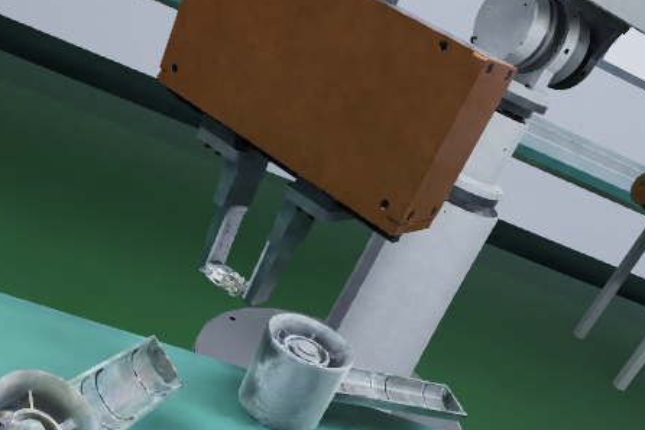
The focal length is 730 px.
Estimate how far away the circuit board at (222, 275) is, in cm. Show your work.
Actual size ≈ 2.6 cm
Edge pixels: (208, 264), (244, 292)
Apparent size = sqrt((244 - 208)^2 + (292 - 264)^2) = 46 px
Distance from the camera = focal length * actual size / apparent size = 730 * 2.6 / 46 = 41.3 cm
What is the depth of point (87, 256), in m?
2.07
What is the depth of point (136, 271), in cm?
211.5
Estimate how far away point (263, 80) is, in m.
0.34
